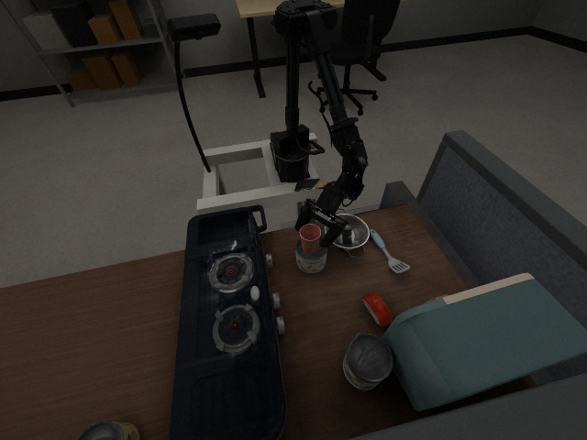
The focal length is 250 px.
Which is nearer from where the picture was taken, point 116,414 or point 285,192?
point 116,414

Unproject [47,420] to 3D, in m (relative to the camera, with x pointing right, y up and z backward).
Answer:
(-0.379, -0.308, -0.390)

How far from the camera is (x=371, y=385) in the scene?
358mm

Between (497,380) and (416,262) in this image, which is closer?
(497,380)

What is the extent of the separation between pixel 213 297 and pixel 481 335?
40.3 centimetres

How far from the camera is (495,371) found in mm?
275

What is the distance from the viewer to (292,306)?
489mm

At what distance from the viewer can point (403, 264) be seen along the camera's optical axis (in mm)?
528

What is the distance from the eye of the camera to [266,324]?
42.3cm

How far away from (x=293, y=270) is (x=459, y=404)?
1.116 ft

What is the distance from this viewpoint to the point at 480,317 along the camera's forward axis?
31.3cm

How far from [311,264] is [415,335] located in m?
0.23

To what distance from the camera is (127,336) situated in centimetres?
46.7

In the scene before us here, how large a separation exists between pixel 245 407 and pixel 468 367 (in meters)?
0.29

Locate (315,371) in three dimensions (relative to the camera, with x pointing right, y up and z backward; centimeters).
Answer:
(3.5, -24.9, -41.6)

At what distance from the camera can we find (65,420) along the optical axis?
38.9cm

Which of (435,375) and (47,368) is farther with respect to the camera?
(47,368)
